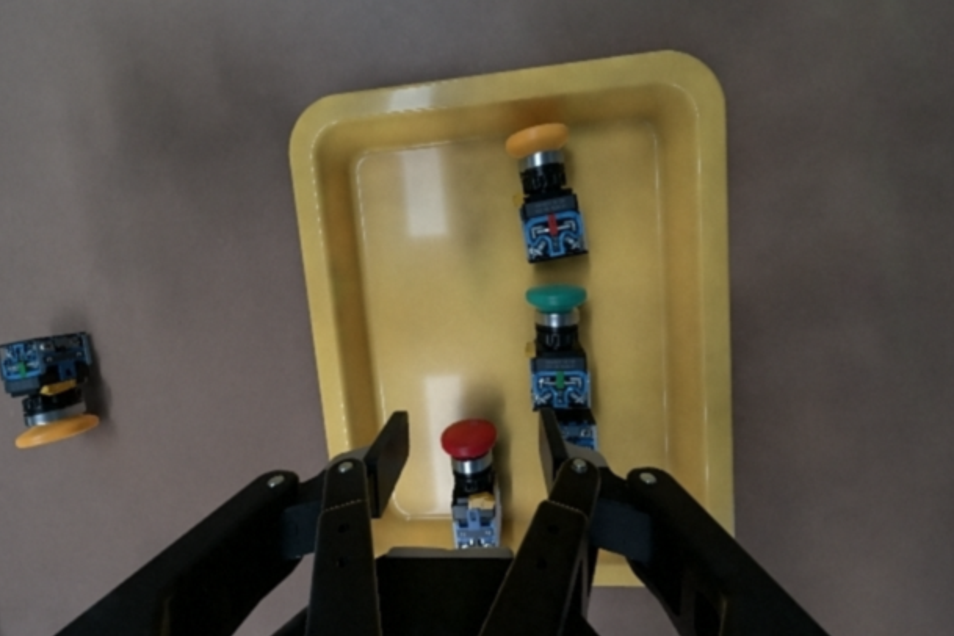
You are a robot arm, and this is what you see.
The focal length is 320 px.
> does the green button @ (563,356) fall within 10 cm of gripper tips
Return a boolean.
true
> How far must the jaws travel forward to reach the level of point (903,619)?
7 cm
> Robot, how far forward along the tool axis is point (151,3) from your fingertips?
10 cm
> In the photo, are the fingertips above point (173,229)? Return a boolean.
false
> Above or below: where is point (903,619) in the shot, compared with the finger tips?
below
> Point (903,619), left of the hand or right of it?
right
